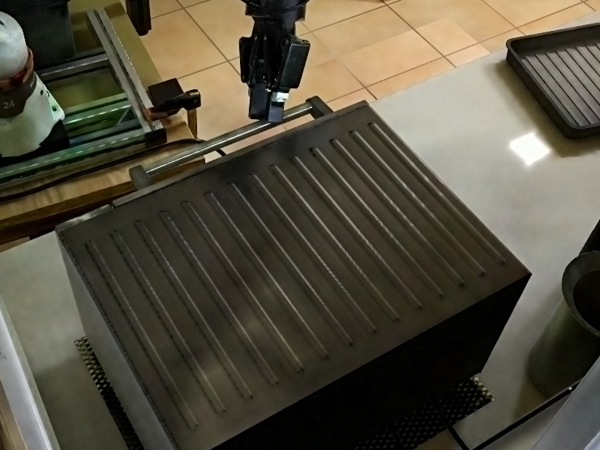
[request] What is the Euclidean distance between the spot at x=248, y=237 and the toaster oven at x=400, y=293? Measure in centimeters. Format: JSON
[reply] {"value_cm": 17.2}
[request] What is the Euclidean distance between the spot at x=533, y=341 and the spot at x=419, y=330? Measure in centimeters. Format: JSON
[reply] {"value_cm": 36.6}
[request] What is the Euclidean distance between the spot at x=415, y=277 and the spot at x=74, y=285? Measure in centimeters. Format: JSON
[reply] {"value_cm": 38.7}
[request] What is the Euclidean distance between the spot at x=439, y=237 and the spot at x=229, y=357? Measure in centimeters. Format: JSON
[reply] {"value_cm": 27.1}
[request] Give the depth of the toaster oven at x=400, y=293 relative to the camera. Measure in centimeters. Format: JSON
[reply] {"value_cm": 81.4}
